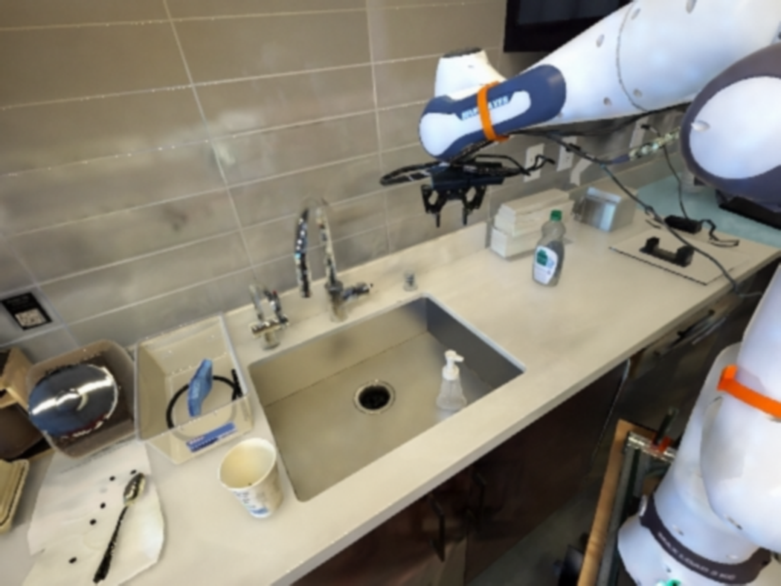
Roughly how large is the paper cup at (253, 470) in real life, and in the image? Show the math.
Physical span ≈ 12.9 cm
Edge pixels: (231, 448), (283, 500)
Span in the image = √((283 − 231)² + (500 − 448)²) = 74 px
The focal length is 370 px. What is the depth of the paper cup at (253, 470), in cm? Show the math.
Distance = focal length × physical span / span in the image = 370 × 12.9 / 74 = 64.5 cm
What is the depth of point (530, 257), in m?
1.27
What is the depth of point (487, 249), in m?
1.34
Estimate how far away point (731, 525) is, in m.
0.36
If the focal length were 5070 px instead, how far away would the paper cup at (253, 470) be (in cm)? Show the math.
Distance = focal length × physical span / span in the image = 5070 × 12.9 / 74 = 883.8 cm
